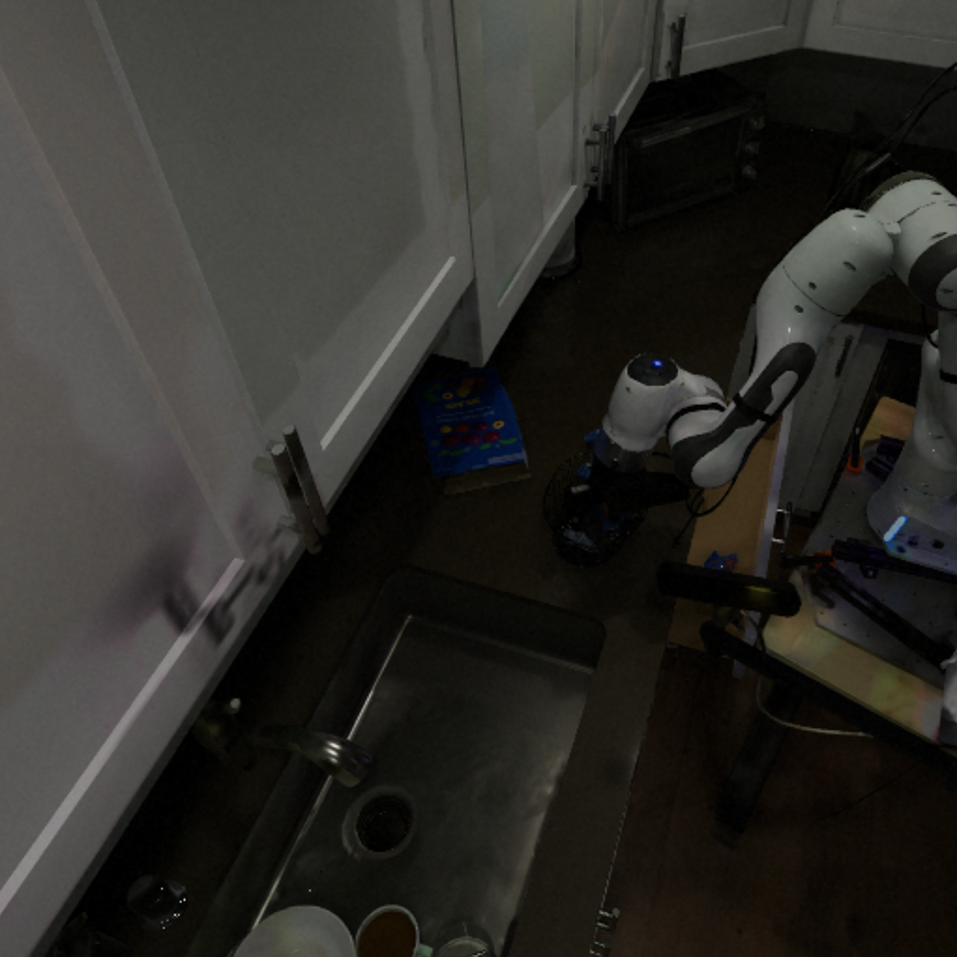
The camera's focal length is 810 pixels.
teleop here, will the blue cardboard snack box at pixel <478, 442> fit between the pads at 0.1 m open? no
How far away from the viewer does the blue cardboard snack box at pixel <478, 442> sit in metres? 1.51 m
